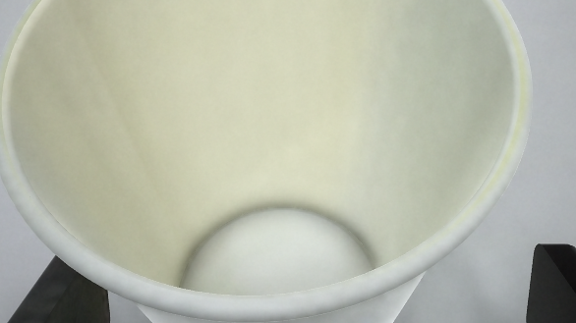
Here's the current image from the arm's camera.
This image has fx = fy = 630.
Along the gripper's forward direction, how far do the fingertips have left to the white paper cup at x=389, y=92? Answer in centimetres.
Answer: 2.0 centimetres
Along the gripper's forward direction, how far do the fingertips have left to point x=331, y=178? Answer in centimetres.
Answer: 4.7 centimetres
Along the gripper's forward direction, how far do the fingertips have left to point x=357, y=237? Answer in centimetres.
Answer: 4.9 centimetres
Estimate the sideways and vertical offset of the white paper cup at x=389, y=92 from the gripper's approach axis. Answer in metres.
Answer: right by 0.017 metres, up by 0.032 metres
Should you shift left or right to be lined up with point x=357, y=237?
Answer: right
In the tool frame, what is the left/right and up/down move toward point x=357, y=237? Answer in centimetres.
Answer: right by 1.2 centimetres, down by 2.2 centimetres
